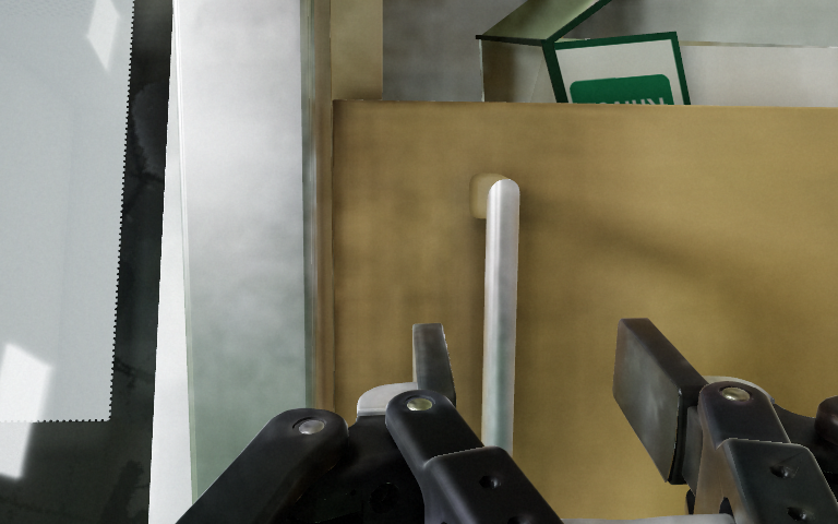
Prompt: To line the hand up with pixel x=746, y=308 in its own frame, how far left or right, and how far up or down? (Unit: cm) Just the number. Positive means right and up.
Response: [+8.9, -1.4]

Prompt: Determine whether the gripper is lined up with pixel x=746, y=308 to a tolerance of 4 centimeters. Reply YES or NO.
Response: NO

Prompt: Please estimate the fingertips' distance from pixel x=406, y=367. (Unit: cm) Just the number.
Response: 7.2

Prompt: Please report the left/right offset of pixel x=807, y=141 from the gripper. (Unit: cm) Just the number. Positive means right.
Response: +10.6

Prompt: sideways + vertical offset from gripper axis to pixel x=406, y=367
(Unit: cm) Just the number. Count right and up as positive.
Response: [-2.9, -3.2]

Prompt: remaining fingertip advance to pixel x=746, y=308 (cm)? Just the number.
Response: 6.3

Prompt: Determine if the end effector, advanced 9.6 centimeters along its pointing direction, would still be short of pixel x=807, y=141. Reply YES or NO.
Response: NO

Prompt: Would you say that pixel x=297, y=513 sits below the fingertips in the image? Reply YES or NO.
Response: YES

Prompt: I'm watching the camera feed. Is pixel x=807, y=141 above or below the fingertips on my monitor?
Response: above

